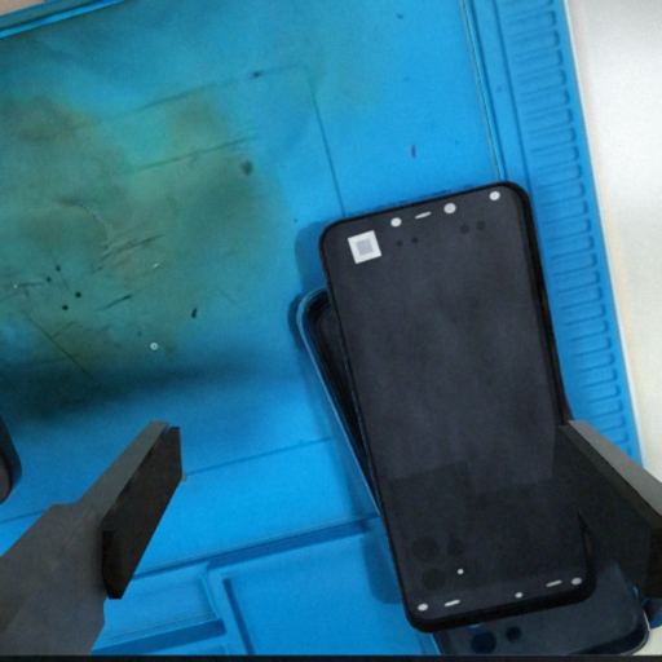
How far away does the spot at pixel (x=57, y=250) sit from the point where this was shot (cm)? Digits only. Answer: 24.6
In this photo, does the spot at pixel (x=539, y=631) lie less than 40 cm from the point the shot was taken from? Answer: yes
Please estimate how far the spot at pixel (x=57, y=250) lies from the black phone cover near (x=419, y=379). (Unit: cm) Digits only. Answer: 14.5
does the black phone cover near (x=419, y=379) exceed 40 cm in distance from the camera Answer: no
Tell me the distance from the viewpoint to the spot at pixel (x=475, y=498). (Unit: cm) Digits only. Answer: 25.2
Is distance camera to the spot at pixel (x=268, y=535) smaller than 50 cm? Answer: yes
